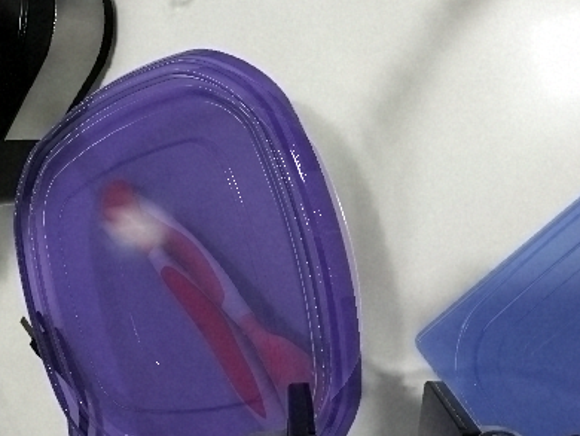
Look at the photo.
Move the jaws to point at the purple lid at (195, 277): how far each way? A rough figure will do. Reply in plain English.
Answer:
The planar move that aligns the end effector with the purple lid at (195, 277) is 2 inches left and 1 inch up.
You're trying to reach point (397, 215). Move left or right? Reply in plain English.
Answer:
Point (397, 215) is positioned to the gripper's right.
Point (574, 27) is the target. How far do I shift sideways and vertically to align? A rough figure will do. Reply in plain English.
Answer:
Before approaching point (574, 27), the arm must first move 3 inches right and 5 inches up.
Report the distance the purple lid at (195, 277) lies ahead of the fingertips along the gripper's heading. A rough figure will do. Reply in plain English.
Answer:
Only counting the approach direction, the purple lid at (195, 277) is forward of the fingertip plane by 2 inches.
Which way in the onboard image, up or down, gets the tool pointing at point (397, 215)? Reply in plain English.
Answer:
In this camera frame, the fingers aim at point (397, 215) once they move up.
